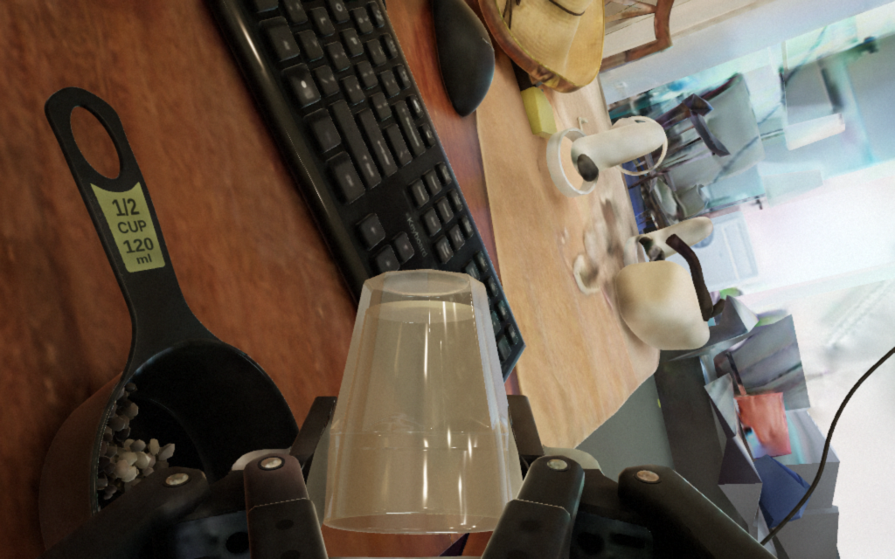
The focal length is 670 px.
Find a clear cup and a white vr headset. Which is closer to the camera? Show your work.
Clear cup: pixel (430, 338), depth ≈ 16.6 cm
White vr headset: pixel (656, 305), depth ≈ 81.8 cm
Compare the depths: 16.6 < 81.8
Answer: clear cup
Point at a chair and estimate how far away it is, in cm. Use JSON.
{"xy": [661, 20], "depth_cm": 153.9}
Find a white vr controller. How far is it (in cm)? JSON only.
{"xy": [607, 155], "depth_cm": 68.8}
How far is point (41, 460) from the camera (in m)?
0.197
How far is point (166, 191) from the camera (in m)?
0.261
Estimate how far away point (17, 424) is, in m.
0.193
